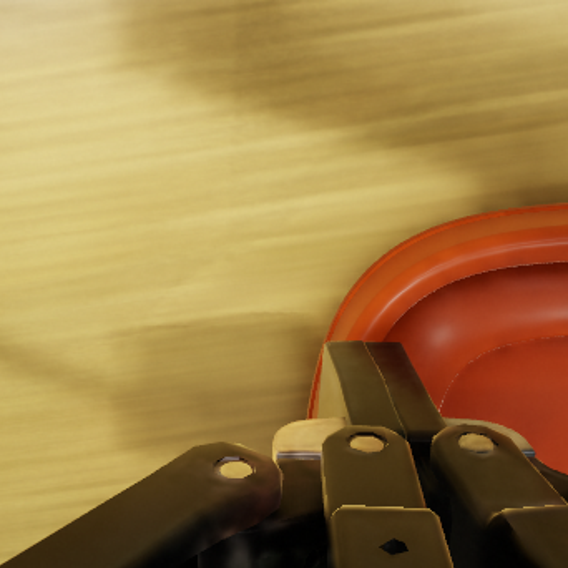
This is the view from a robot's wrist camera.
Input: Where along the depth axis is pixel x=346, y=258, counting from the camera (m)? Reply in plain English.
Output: The camera is 0.178 meters from pixel x=346, y=258.
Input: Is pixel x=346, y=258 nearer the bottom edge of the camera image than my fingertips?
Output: No.
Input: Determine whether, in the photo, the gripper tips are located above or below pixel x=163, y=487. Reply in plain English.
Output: In the photo, the gripper tips are above pixel x=163, y=487.
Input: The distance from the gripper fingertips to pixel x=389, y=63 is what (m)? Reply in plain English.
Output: Roughly 0.058 meters.
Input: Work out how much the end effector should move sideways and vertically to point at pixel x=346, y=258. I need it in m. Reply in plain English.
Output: 0.001 meters left and 0.020 meters up, roughly.
